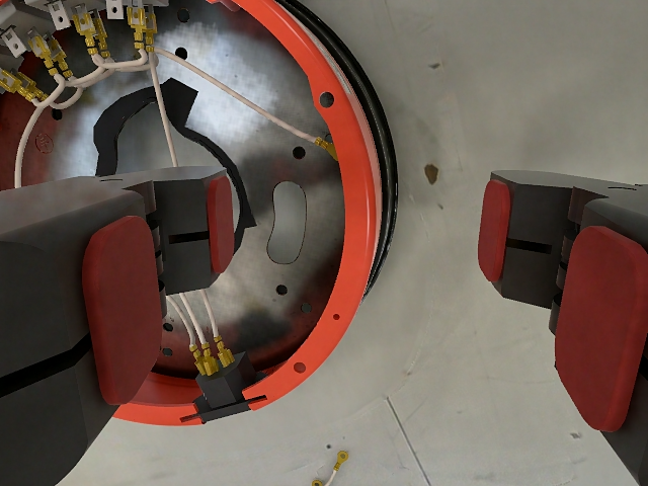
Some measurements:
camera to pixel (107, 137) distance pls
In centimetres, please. 20.4 cm
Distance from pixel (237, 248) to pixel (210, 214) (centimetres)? 8.0 cm
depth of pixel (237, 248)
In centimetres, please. 21.2 cm
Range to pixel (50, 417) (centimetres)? 6.1 cm
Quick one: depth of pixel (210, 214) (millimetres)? 134 mm
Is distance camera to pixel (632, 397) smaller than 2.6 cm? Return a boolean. false
